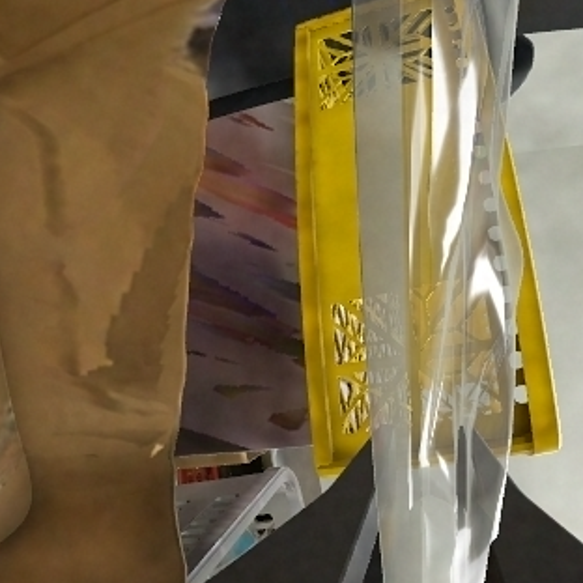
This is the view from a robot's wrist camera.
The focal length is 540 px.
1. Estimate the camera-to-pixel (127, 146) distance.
0.301 metres.
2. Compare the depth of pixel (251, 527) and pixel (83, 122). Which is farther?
Pixel (251, 527).
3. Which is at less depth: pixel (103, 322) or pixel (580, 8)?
Pixel (103, 322).
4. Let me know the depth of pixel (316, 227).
0.311 metres.
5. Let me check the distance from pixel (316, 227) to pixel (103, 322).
0.137 metres.
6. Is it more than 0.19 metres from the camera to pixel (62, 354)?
Yes.
